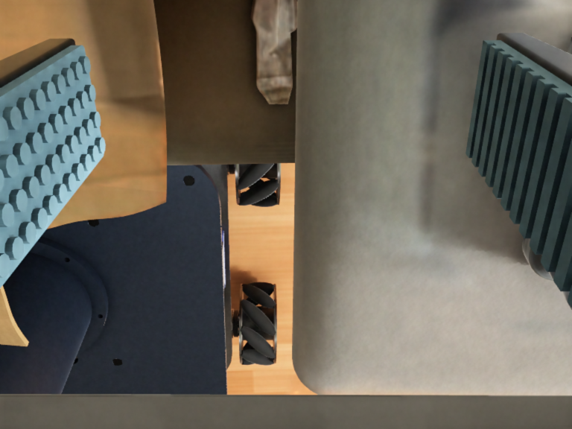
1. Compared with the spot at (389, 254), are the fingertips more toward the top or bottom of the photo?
top
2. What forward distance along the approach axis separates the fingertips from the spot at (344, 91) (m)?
approximately 0.061 m
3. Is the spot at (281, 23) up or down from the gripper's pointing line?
down
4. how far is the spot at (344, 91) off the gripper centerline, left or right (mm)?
right: 17 mm
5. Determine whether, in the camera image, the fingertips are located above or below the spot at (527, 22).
below
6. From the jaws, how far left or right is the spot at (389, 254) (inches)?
right: 1.5 in
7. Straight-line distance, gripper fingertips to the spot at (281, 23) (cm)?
approximately 28.2 cm
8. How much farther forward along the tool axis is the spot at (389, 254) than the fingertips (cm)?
approximately 6.0 cm
